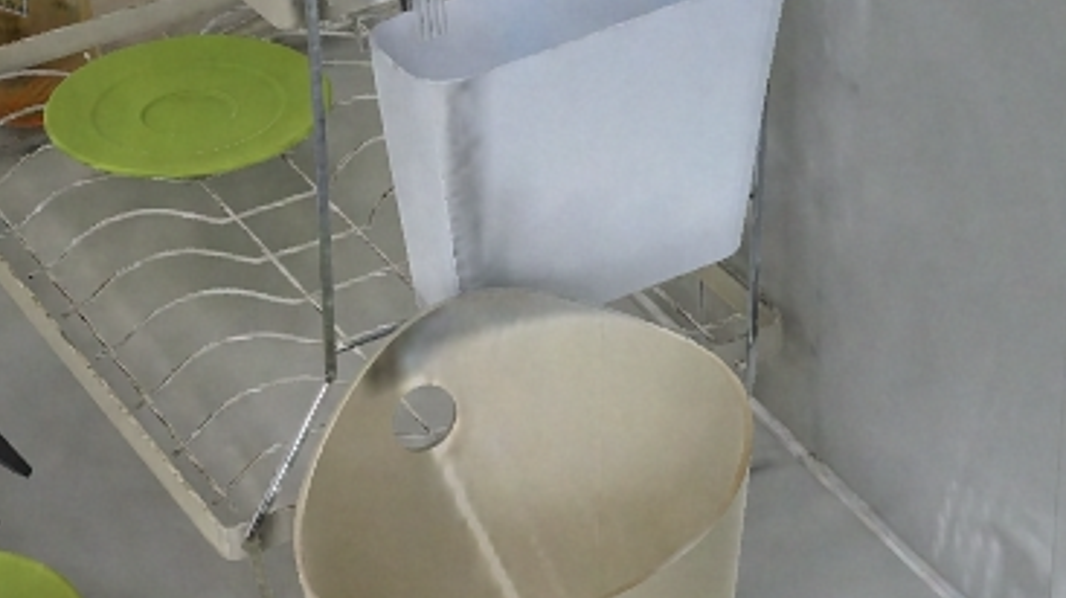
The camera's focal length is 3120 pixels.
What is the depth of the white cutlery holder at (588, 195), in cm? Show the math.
Actual size ≈ 13.4 cm
Edge pixels: (389, 155), (766, 82)
Apparent size = √((766 − 389)² + (155 − 82)²) = 384 px
Depth = focal length × actual size ÷ apparent size = 3120 × 13.4 ÷ 384 = 108.9 cm
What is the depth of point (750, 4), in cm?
103.9
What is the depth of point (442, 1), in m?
1.044
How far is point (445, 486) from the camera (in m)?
1.083
